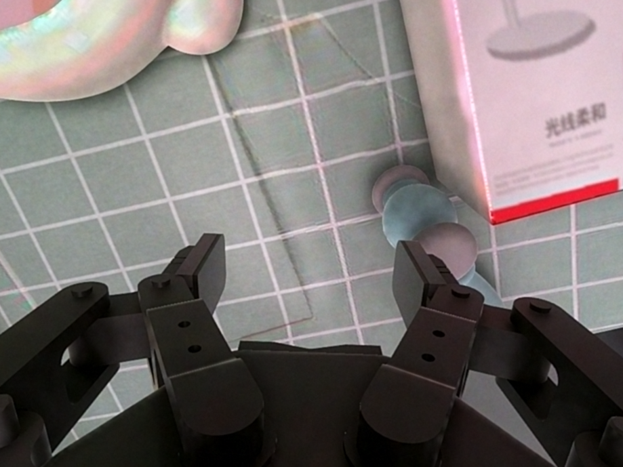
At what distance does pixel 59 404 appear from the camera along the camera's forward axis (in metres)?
0.09

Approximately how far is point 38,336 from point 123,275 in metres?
0.20

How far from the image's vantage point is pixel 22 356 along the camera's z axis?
8.1 centimetres

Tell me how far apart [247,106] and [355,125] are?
0.06 meters

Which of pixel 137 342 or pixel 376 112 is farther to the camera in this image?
pixel 376 112

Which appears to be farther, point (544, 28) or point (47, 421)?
point (544, 28)

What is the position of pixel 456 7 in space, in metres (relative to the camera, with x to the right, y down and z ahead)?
(0.050, -0.078, 0.146)

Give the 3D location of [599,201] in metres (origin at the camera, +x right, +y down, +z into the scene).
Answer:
(0.173, -0.019, 0.254)

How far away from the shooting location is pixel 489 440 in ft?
0.22

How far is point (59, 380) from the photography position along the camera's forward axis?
8.9 cm

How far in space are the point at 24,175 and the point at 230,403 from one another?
0.849 feet

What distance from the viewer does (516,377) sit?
4.27 inches

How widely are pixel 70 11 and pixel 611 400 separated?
22.3 cm

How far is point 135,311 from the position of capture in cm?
10.7

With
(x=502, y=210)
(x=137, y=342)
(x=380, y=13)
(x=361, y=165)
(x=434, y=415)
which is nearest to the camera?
(x=434, y=415)

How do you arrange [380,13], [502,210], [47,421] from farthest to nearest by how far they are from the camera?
[380,13] → [502,210] → [47,421]

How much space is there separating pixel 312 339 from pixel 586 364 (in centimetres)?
22.0

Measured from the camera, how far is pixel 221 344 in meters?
0.08

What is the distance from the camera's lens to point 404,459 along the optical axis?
5.7 centimetres

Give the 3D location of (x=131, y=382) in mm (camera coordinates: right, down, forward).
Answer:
(-135, 112, 310)

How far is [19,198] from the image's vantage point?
25.9 centimetres

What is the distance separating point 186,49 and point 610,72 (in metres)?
0.18

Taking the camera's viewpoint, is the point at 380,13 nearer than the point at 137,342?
No
